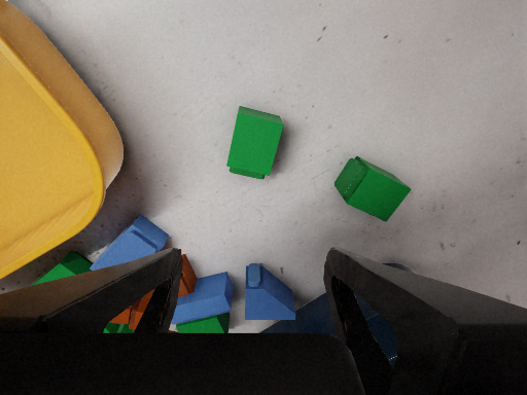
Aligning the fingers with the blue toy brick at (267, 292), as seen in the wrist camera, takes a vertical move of 10.0 centimetres down.
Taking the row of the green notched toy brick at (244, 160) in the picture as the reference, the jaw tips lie below it.
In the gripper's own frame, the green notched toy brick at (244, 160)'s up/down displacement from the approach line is 2.2 centimetres up.
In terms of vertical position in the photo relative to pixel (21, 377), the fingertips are further up.
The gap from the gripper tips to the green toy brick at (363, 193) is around 12.9 centimetres.
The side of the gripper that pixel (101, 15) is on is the left.
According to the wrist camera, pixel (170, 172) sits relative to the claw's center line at 0.5 centimetres up.
